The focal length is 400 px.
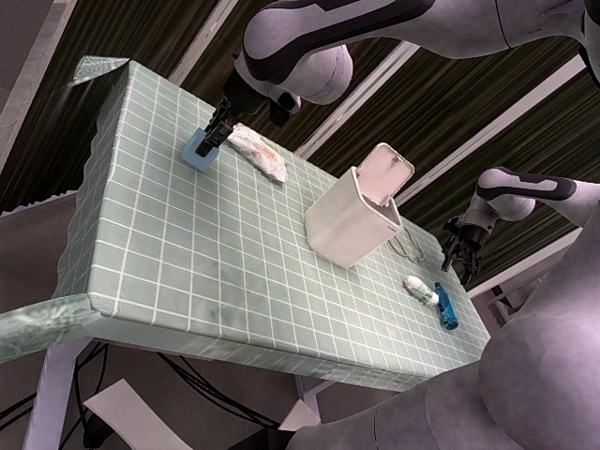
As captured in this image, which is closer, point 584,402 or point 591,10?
point 584,402

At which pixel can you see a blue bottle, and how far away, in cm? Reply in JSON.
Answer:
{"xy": [443, 298], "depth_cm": 113.9}

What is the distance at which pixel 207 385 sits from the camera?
1.325 m

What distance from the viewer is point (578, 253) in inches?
12.86

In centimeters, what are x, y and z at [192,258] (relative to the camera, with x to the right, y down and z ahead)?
(-16.7, 5.2, 62.2)

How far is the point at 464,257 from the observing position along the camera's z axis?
3.847ft

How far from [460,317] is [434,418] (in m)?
0.941

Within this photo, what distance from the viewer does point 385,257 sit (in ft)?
3.703

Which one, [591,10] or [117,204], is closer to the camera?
[591,10]

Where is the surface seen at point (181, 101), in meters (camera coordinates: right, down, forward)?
(-0.264, -0.274, 0.891)

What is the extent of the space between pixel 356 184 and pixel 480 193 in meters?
0.470

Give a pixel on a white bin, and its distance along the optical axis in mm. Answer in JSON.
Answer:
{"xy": [367, 215], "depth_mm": 811}

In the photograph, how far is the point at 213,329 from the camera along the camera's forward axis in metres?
0.565

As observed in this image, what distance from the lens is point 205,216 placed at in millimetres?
706

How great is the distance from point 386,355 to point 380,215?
0.951 ft

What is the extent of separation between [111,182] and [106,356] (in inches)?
30.30

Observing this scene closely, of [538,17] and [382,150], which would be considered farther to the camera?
[382,150]

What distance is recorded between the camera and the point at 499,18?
0.421 meters

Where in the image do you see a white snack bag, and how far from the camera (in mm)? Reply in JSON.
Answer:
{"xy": [261, 153], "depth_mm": 924}

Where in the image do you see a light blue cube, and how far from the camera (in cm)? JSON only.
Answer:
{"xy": [200, 163], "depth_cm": 76.7}

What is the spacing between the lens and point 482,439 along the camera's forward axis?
365mm
